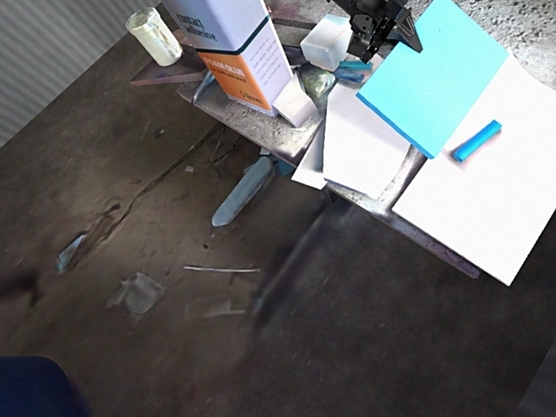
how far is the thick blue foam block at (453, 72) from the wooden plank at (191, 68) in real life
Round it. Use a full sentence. The distance separating the wooden plank at (191, 68) and the thick blue foam block at (453, 72) is roughly 68 centimeters.
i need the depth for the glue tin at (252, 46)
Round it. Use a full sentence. The distance from the camera to the glue tin at (252, 46) is 62 centimeters.
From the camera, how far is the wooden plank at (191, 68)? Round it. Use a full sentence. In this image, the depth of the wooden plank at (191, 68) is roughly 91 centimeters.
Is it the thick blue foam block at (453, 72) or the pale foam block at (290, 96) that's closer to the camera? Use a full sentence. Comparing how far the thick blue foam block at (453, 72) and the pale foam block at (290, 96) are from the camera, the nearer is the thick blue foam block.
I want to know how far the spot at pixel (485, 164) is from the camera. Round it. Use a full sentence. The distance between the lens and the spot at pixel (485, 164) is 54 centimeters.
